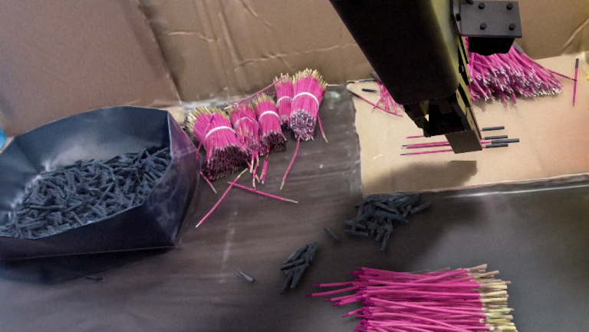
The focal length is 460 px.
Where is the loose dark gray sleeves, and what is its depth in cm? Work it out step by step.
Pixel: (402, 199)
Endpoints: (353, 230), (414, 194)
Apparent span = √((414 - 353)² + (230 - 194)²) = 71 px
True span ≈ 6.2 cm
Depth = focal length · true span / apparent span = 460 · 6.2 / 71 = 40.2 cm
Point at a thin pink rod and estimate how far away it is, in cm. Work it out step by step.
Pixel: (408, 292)
Endpoints: (359, 292), (506, 294)
Apparent span = √((506 - 359)² + (294 - 292)²) = 147 px
True span ≈ 9.2 cm
Depth = focal length · true span / apparent span = 460 · 9.2 / 147 = 28.8 cm
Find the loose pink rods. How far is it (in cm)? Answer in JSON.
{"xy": [264, 172], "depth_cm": 47.9}
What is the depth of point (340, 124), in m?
0.53
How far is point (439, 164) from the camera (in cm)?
42.5
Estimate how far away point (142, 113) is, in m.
0.48
